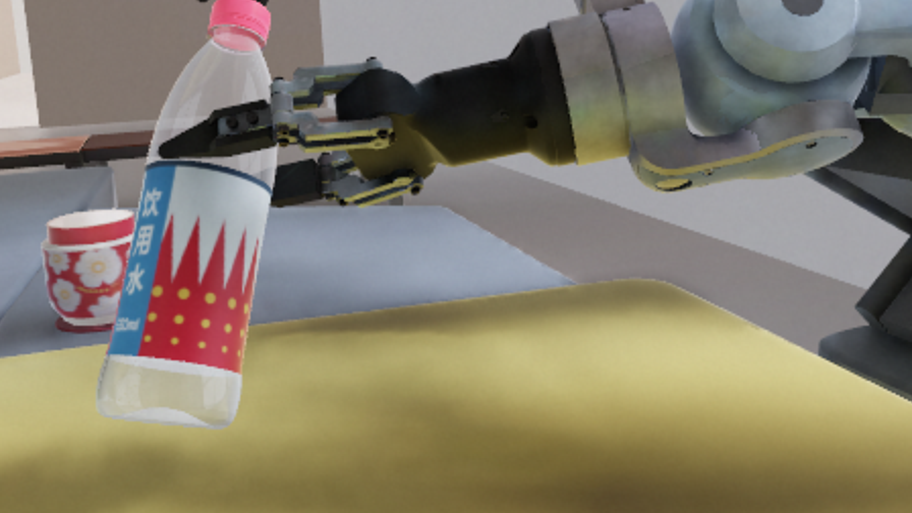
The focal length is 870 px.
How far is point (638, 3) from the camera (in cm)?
42.9
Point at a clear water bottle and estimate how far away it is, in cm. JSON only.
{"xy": [147, 369], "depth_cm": 39.1}
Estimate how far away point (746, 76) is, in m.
0.397
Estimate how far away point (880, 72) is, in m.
0.410
